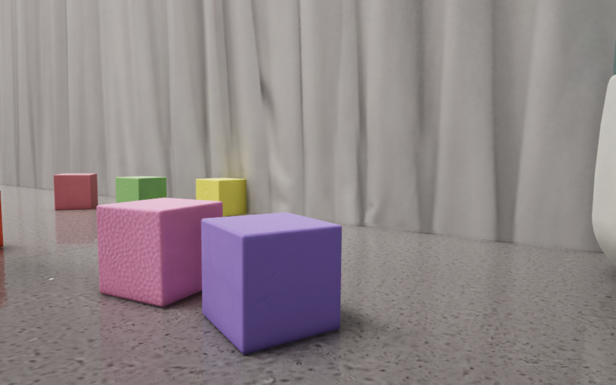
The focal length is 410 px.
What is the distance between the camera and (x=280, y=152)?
1.890 ft

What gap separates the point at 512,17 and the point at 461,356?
0.360m

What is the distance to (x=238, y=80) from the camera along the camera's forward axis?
2.015 ft

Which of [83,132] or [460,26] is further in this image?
[83,132]

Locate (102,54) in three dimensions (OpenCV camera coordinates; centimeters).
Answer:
(-41.7, -28.0, 83.6)

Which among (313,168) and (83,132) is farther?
(83,132)

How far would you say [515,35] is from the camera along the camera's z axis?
0.406 m

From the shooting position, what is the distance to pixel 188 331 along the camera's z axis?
201 mm

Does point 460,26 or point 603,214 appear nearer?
point 603,214

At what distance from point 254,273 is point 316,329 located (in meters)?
0.046

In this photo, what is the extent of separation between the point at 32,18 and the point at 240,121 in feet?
2.516

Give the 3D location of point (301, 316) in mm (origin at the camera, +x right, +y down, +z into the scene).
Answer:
(-3, 57, 190)

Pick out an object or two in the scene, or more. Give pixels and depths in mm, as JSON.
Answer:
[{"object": "red block", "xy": [86, 190], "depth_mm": 649}, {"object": "pink block", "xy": [146, 231], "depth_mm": 231}]

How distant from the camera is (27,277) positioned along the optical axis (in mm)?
286

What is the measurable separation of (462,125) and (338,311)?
1.001 feet

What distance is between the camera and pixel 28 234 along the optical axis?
1.444 ft

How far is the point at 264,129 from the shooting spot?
595 mm

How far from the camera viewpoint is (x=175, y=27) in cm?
69.2
